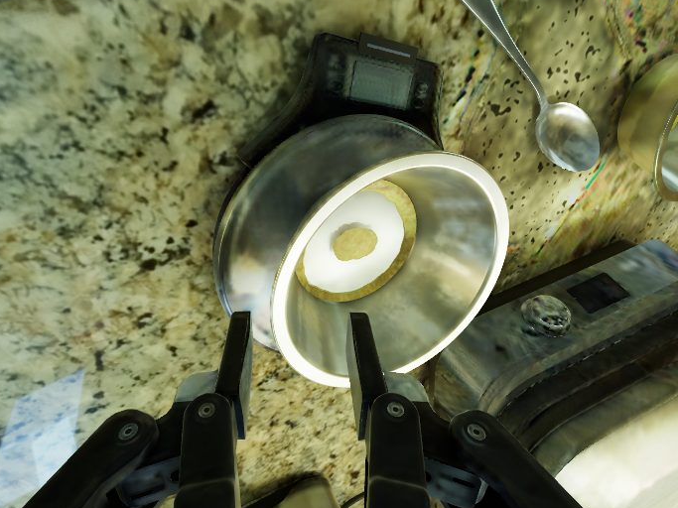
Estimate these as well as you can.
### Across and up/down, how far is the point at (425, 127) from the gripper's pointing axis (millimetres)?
right: 79, then up: 49

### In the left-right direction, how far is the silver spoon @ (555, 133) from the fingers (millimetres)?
right: 202

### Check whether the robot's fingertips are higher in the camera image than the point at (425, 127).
nope

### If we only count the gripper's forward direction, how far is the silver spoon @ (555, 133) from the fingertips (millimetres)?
187

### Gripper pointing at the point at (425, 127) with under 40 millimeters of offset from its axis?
nope

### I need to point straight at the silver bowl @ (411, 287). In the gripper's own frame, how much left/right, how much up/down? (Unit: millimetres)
right: 74, then down: 47

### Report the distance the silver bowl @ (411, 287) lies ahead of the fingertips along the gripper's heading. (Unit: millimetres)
92

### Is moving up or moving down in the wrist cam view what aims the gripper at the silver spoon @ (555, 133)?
up

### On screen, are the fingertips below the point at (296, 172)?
yep

